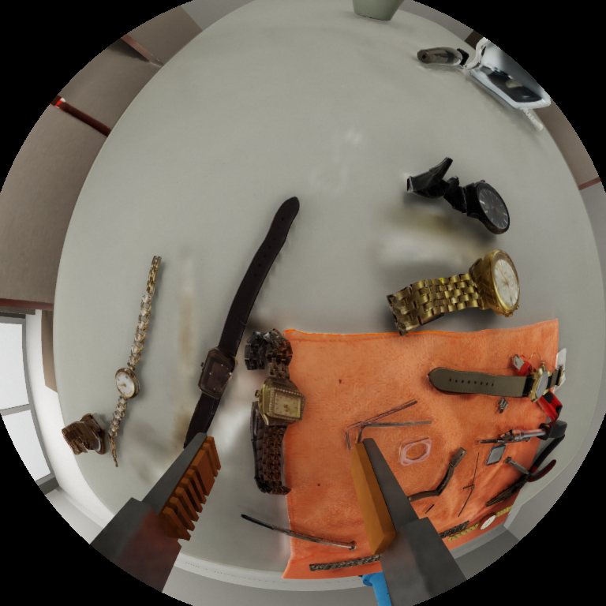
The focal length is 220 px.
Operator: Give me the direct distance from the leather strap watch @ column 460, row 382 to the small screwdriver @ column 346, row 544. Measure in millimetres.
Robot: They're about 159 millimeters apart.
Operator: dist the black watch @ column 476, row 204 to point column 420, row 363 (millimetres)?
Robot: About 122 millimeters.
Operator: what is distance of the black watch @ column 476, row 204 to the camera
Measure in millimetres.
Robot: About 117 millimeters.
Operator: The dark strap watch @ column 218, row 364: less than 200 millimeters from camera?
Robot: yes
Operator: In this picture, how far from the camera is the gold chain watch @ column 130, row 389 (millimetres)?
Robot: About 115 millimeters.
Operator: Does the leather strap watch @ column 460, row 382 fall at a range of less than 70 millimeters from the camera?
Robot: no
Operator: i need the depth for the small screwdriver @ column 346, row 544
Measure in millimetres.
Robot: About 99 millimeters.
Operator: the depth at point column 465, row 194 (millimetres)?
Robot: Estimated at 123 millimeters.
